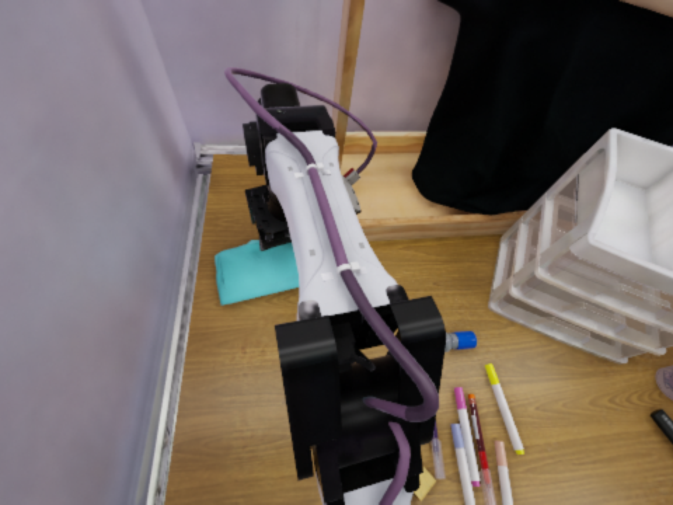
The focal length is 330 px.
Operator: how far behind the spot at (59, 467), depth-wise, is the white drawer organizer at (651, 219)? Use metres. Tell me briefly.
Robot: 0.136 m behind.
Operator: Of the yellow-capped marker pen at (515, 442) and the spot at (63, 37), which is a longer way from the camera? Answer in a sentence.
Robot: The yellow-capped marker pen at (515, 442) lies farther out.
Operator: Can you tell how far the spot at (659, 237) is from the camera? Use metres. Tell me briefly.
Robot: Roughly 0.418 m.
Operator: distance from camera to the spot at (225, 383)? Use metres. Answer in a sentence.
Robot: I'd say 0.481 m.
Operator: How far into the scene is the spot at (157, 490), counting from the camera? Use metres. Tell me briefly.
Robot: About 0.429 m from the camera.
Operator: Is it the spot at (435, 372) or the spot at (52, 382) that's farther from the camera? Tell me briefly.
Robot: Farther: the spot at (52, 382)
Operator: Could you work out the distance between the white drawer organizer at (651, 219) and the yellow-capped marker pen at (515, 442)? Use metres. Tell me briefly.
Robot: Estimated: 0.353 m.
